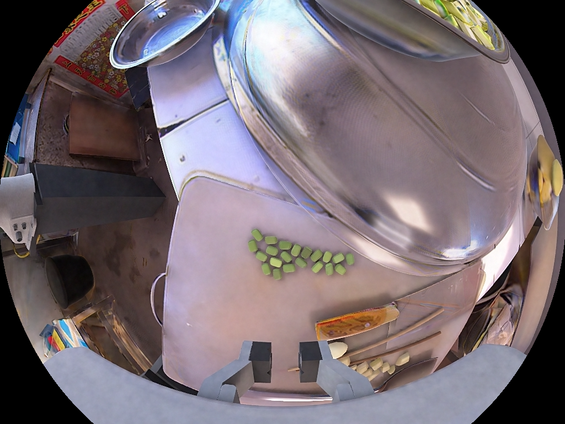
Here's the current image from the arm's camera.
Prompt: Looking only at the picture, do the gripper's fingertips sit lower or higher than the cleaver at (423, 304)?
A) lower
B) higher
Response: A) lower

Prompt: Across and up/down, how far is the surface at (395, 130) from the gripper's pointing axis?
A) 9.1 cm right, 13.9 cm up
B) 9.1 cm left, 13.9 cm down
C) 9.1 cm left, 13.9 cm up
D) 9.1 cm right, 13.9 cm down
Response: A) 9.1 cm right, 13.9 cm up

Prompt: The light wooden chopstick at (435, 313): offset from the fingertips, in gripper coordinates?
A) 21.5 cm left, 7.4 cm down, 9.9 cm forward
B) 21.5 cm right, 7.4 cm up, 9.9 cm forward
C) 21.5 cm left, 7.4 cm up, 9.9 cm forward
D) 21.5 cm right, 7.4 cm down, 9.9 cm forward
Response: D) 21.5 cm right, 7.4 cm down, 9.9 cm forward

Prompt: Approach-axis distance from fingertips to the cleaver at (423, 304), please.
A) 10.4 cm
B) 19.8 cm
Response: A) 10.4 cm

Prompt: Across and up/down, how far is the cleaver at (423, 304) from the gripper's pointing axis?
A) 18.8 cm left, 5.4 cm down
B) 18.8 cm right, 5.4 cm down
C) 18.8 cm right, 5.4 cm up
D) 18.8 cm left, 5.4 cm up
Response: B) 18.8 cm right, 5.4 cm down

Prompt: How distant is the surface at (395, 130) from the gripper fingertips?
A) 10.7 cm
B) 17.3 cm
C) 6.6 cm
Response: B) 17.3 cm

